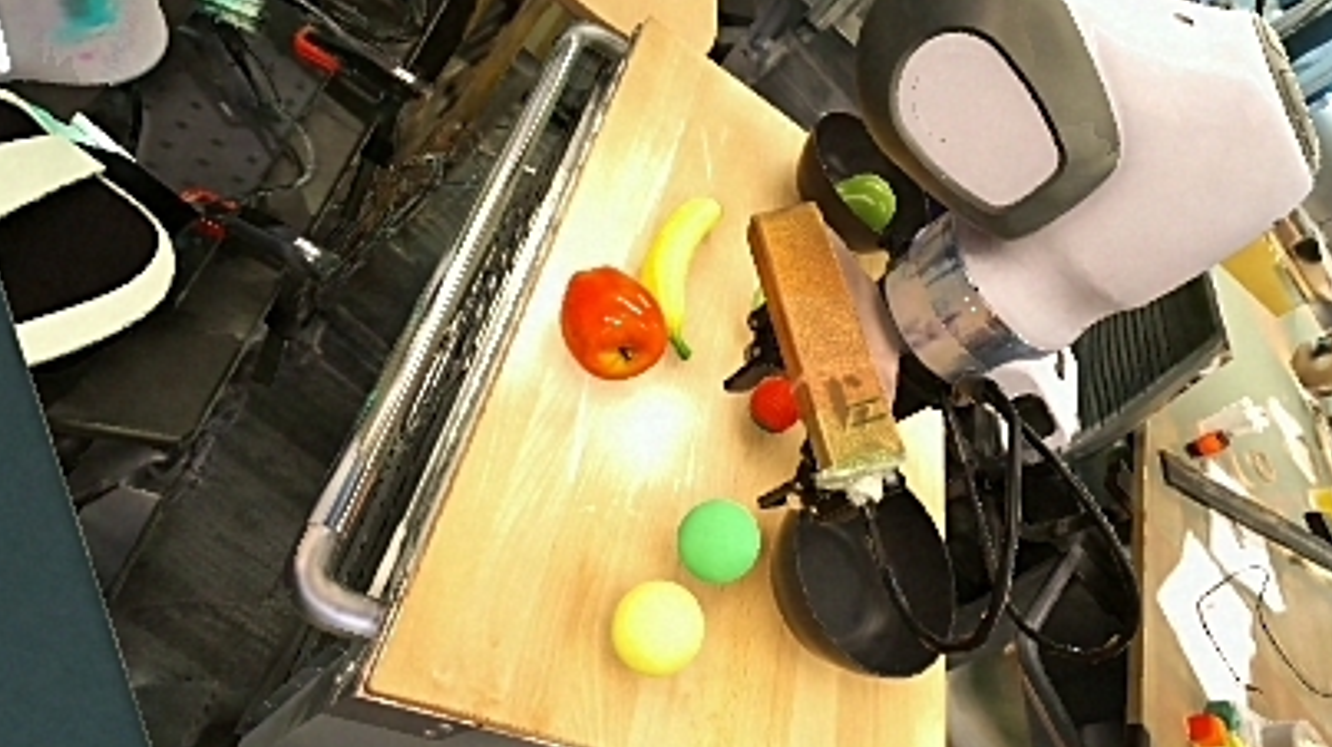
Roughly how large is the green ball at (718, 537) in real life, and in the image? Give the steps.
Real span ≈ 5.7 cm
Edge pixels: (718, 499), (718, 581)
Span in the image = 581 − 499 = 82 px
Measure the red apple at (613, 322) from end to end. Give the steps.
Real span ≈ 8.1 cm
Edge pixels: (613, 267), (613, 379)
Span in the image = 379 − 267 = 112 px
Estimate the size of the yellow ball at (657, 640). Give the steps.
Real span ≈ 5.7 cm
Edge pixels: (657, 582), (657, 676)
Span in the image = 676 − 582 = 94 px
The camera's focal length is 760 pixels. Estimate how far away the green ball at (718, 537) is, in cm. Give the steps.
Depth = focal length × real span ÷ span in the image = 760 × 5.7 ÷ 82 = 52.8 cm
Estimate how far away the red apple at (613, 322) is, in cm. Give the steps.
Depth = focal length × real span ÷ span in the image = 760 × 8.1 ÷ 112 = 55.0 cm
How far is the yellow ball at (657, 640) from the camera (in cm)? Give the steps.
Depth = focal length × real span ÷ span in the image = 760 × 5.7 ÷ 94 = 46.1 cm
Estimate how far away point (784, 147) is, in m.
0.875
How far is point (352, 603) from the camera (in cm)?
44.3
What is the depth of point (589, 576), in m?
0.516
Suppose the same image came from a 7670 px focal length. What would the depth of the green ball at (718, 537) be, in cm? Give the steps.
Depth = focal length × real span ÷ span in the image = 7670 × 5.7 ÷ 82 = 533.2 cm
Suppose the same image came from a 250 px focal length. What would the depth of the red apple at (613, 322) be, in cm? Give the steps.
Depth = focal length × real span ÷ span in the image = 250 × 8.1 ÷ 112 = 18.1 cm
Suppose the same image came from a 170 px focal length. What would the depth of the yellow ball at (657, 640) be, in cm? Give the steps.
Depth = focal length × real span ÷ span in the image = 170 × 5.7 ÷ 94 = 10.3 cm
